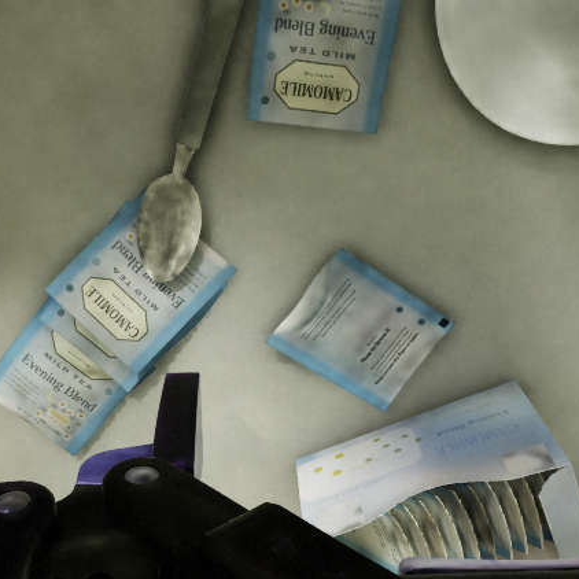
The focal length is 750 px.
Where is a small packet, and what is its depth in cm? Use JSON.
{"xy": [339, 336], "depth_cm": 40.5}
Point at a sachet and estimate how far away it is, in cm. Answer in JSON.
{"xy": [22, 380], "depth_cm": 41.6}
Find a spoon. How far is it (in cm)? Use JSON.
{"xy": [170, 206], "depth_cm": 37.8}
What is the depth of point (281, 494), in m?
0.447
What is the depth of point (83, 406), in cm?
42.1
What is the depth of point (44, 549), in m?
0.103
